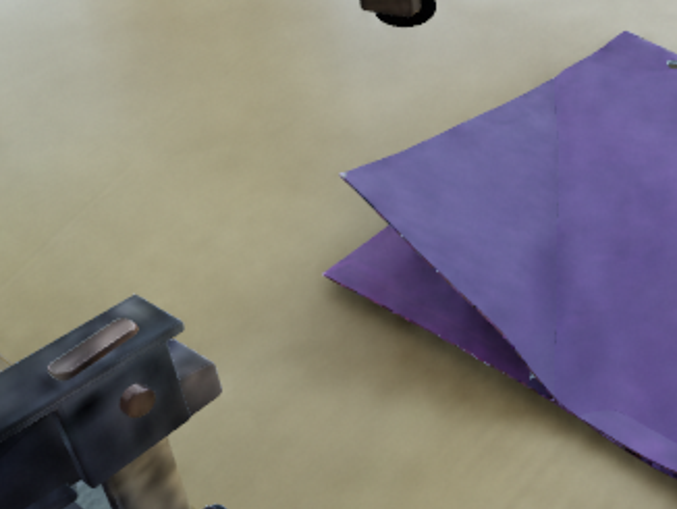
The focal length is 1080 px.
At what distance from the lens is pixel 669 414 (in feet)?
1.232

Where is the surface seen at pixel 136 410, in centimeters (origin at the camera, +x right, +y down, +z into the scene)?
(-4.1, 3.1, 23.0)

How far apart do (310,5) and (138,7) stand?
109 mm

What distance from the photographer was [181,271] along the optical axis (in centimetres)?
47.4

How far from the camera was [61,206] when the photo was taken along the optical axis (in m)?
0.520

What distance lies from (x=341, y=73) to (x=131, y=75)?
0.118 m

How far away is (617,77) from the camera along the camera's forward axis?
0.530 meters

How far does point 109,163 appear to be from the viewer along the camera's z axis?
54.3 centimetres

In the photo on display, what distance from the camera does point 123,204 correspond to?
51.5cm

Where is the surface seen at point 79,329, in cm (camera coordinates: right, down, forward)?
(-5.3, 1.5, 23.3)

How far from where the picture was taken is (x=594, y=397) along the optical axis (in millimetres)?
384

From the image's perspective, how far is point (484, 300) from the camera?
0.396 meters

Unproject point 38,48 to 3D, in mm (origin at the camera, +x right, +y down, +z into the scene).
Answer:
(-175, -121, 643)

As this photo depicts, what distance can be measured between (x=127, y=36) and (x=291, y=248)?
0.234m

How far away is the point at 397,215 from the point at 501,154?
3.12 inches

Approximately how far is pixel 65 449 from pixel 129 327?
0.027m

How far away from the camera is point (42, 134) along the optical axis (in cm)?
57.1
